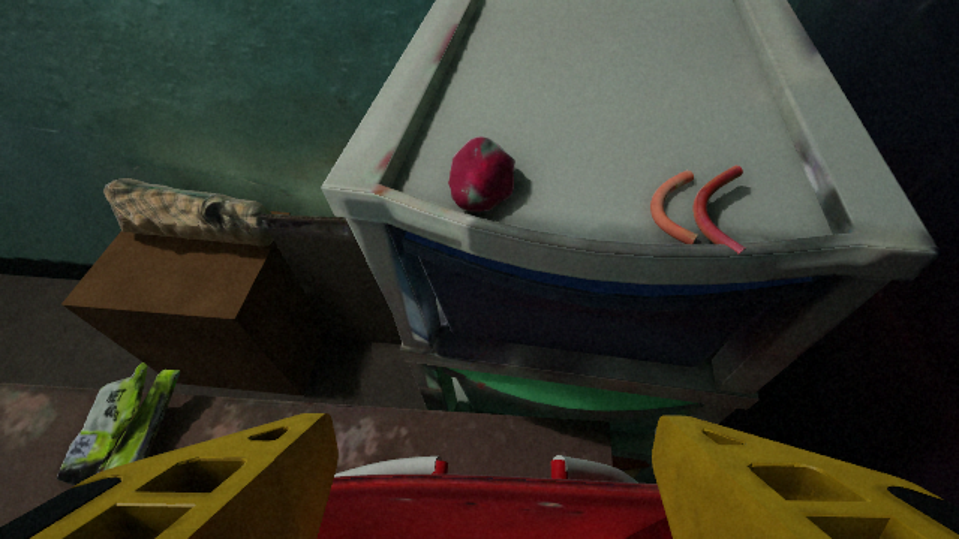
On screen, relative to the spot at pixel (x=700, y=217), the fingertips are lower.
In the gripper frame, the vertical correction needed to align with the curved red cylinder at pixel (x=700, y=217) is 10 millimetres up.
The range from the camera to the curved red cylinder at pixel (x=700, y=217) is 196 millimetres.
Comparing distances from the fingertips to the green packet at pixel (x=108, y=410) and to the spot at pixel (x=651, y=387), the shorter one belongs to the spot at pixel (x=651, y=387).
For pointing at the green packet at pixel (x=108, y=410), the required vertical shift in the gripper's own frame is down.
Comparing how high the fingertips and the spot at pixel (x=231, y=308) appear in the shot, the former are lower.
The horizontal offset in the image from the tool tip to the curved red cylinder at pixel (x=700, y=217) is 92 millimetres right.
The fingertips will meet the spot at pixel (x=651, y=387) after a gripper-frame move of 116 millimetres right, 140 millimetres down and 186 millimetres forward.
